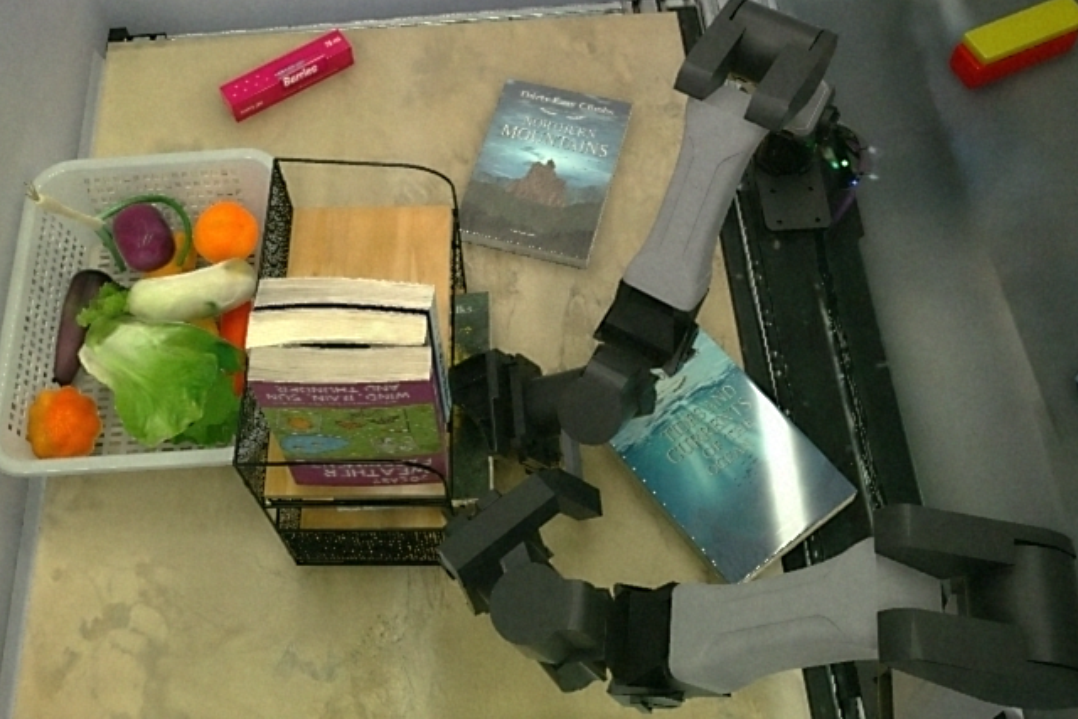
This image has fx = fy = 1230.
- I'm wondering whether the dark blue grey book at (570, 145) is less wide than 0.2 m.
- Yep.
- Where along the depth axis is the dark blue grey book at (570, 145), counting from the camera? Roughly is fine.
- 1.4 m.
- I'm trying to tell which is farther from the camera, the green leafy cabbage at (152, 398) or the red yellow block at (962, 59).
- The red yellow block.
